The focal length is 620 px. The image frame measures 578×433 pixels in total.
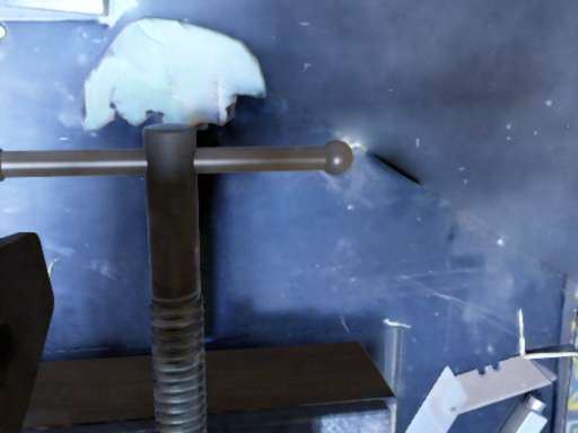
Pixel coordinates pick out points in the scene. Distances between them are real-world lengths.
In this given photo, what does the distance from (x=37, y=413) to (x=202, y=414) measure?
0.227ft

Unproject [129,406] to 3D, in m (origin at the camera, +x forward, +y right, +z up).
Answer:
(0.203, -0.052, -0.062)

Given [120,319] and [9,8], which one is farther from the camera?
[120,319]

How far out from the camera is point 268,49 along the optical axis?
0.22 m

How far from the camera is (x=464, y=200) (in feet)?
0.81

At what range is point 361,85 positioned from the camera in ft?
0.74

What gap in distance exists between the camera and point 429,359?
0.26 metres

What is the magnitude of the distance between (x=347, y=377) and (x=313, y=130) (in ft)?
0.30

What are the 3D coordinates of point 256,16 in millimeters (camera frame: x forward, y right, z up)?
(215, -11, 69)

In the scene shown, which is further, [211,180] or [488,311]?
[488,311]

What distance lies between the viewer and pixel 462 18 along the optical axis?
227 mm

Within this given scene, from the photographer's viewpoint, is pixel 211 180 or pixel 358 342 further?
pixel 358 342

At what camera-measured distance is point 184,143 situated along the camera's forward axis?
5.42 inches

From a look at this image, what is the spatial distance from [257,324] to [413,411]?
0.08 m

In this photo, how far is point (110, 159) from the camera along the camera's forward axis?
13.8 cm

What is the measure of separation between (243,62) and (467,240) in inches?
4.50

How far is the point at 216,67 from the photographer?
20.5cm
